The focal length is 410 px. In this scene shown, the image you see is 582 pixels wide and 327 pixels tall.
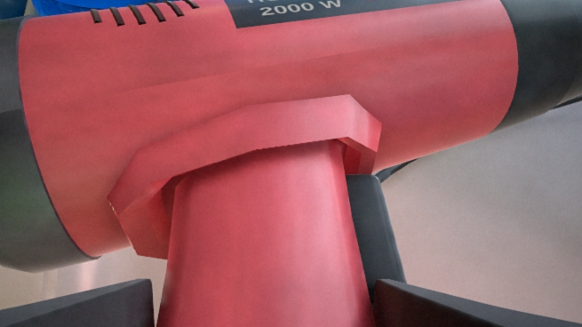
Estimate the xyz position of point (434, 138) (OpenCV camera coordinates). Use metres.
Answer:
(0.044, -0.008, 0.128)

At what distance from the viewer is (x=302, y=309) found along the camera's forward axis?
7.1 centimetres

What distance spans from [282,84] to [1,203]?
69 mm

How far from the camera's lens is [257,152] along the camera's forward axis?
0.096 m

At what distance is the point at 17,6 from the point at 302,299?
1.278 metres

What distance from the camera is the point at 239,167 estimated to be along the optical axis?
93 millimetres

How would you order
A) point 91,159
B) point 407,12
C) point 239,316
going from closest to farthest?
1. point 239,316
2. point 91,159
3. point 407,12

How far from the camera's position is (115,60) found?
0.093m

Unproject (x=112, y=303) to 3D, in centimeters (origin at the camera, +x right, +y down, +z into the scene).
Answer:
(-2.7, 2.1, 6.1)

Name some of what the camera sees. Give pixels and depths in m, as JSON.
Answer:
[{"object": "red heat gun", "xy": [291, 92], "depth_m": 0.103}]

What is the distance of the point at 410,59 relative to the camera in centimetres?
11.3

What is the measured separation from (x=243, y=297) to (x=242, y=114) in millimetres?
44

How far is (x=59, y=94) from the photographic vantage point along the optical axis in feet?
0.290

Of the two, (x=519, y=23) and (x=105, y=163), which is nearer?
(x=105, y=163)

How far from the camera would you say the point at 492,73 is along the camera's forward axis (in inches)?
4.81

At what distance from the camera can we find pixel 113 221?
10.0cm

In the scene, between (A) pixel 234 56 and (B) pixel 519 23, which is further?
(B) pixel 519 23
